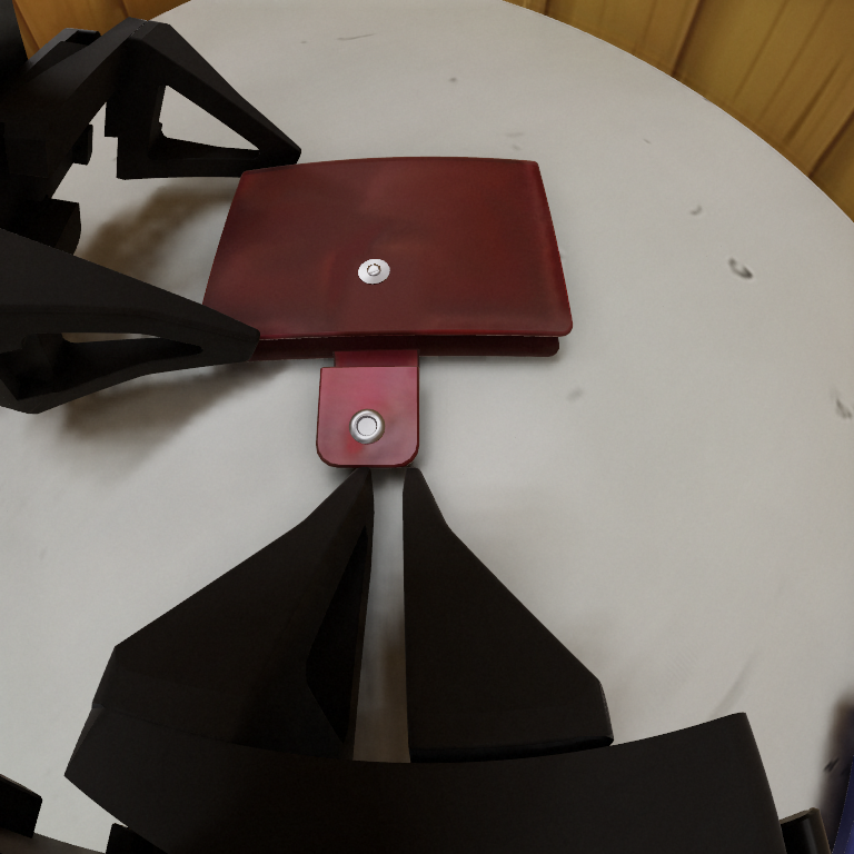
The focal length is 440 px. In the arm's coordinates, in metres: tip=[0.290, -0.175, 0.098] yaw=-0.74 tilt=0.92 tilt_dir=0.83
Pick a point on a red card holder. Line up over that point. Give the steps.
Red card holder: pixel (484, 225)
Going straight down, the gripper lands at: (392, 492)
Offset right in the image ≈ 0.027 m
Offset up in the image ≈ 0.077 m
Image right, in the arm's axes = (cos(yaw), sin(yaw)) = (cos(-0.74), sin(-0.74)) = (0.738, -0.674)
Image up, in the arm's axes = (-sin(yaw), cos(yaw)) = (0.674, 0.738)
Move = offset right · image right + offset up · image up = 0.027 · (0.738, -0.674) + 0.077 · (0.674, 0.738) = (0.072, 0.039) m
Goal = tip + move = (0.290, -0.175) + (0.072, 0.039) = (0.362, -0.136) m
Distance to move = √(0.072² + 0.039²) = 0.082 m
Lined up before the move (within 0.02 m)? 0.082 ≥ 0.02, so no
